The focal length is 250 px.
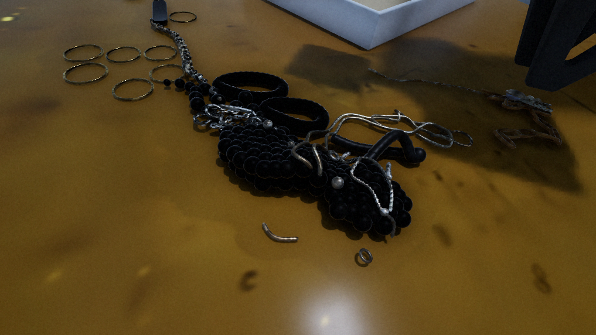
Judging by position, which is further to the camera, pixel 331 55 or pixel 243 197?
pixel 331 55

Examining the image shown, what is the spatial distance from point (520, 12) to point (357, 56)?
0.247m

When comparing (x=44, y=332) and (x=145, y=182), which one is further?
(x=145, y=182)

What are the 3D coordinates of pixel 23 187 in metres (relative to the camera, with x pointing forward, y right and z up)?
(0.087, -0.097, -0.007)

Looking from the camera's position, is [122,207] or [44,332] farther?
[122,207]

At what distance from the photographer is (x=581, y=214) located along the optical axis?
10.1cm

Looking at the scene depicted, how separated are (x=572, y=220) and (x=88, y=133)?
0.203m

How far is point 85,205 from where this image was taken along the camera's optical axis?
8.4cm

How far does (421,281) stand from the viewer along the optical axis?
0.079 metres

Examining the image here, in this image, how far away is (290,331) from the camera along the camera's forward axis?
0.220 ft

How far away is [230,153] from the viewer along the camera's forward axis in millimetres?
90

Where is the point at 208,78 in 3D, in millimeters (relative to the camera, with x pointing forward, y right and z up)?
(139, -51, 51)

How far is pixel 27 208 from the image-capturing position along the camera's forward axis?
0.269 ft

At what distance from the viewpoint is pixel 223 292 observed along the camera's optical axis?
71 mm

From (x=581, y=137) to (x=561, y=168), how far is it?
0.038 m

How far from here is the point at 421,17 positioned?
8.12 inches
